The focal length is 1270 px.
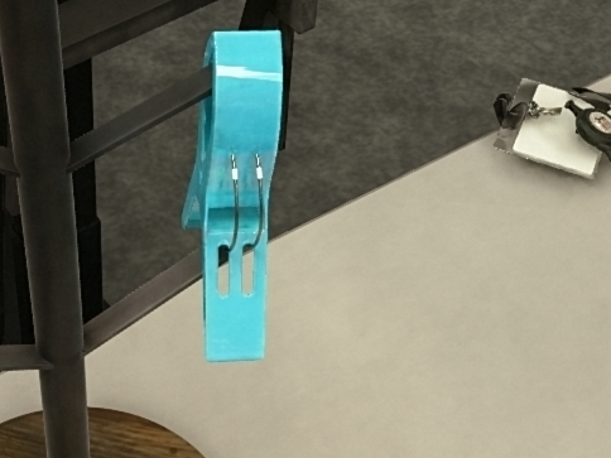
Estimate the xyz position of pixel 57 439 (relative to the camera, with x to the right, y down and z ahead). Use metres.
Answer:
(-0.106, 0.090, 0.537)

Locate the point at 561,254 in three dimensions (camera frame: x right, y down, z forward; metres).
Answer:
(0.161, 0.016, 0.825)

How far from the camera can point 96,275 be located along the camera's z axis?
131.8cm

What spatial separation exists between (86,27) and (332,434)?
1.135ft

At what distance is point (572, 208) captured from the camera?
2.802ft

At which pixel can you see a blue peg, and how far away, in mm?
(254, 81), 414 mm

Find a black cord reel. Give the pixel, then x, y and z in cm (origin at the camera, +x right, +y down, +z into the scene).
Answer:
(593,124), at (19.1, -6.9, 87.2)

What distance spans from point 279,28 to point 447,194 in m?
0.241

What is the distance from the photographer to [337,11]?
2.202 m

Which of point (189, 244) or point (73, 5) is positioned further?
point (189, 244)

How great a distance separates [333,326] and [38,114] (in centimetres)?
38.6

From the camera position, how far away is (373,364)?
2.456ft

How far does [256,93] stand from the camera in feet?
1.361

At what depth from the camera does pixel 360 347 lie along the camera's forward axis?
2.481 feet

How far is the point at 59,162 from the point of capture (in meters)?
0.424

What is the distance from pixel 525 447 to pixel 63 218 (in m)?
0.368

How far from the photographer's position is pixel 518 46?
218.1cm
